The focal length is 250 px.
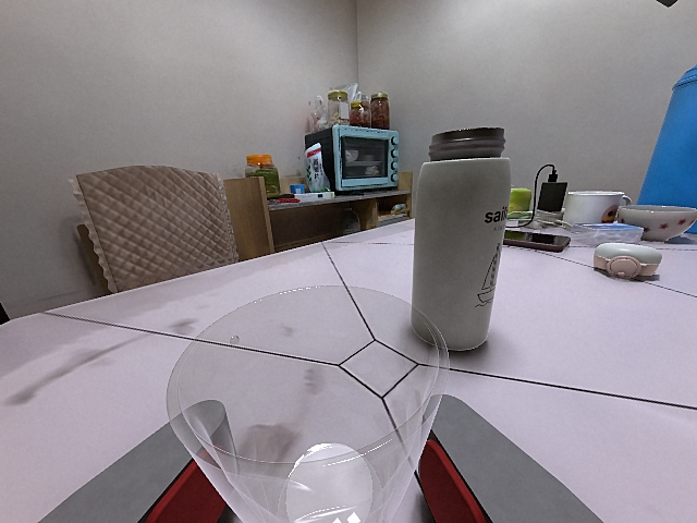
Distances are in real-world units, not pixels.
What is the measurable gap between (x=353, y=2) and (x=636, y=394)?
1.966m

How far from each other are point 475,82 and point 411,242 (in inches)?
39.44

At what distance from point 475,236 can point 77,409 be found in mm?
290

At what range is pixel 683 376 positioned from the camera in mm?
167

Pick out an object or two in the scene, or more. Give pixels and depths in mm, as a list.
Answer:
- insulated bottle (462, 241): 169 mm
- black smartphone (552, 246): 420 mm
- clear cup (359, 374): 124 mm
- white printed bowl (664, 229): 433 mm

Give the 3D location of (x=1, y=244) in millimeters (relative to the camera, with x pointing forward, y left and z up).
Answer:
(759, 1069, 52)

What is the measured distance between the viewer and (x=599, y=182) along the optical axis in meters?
0.868

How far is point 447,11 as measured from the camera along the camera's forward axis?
108.0cm

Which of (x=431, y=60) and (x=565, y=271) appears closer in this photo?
(x=565, y=271)

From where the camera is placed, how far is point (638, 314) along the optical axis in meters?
0.239

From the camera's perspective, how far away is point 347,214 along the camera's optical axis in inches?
48.42

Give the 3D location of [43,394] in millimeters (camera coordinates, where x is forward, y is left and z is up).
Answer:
(177, 219, -96)

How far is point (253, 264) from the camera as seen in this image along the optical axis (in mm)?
436

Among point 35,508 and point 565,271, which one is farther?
point 565,271

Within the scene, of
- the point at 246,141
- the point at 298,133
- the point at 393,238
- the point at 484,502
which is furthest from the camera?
the point at 298,133

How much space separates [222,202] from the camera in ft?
3.300

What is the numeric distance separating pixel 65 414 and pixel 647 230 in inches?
31.40

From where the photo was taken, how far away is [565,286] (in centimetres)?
30.2
